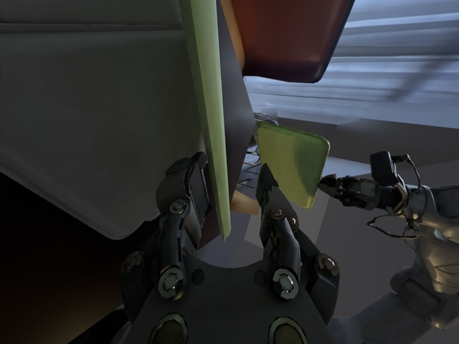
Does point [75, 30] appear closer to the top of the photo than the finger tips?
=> yes
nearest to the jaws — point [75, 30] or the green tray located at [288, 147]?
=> point [75, 30]
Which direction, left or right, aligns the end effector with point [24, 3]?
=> left
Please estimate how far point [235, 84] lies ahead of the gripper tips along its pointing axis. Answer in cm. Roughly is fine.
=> approx. 39 cm
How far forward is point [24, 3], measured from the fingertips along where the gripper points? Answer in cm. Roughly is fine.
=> approx. 5 cm
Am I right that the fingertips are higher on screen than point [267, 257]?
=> yes
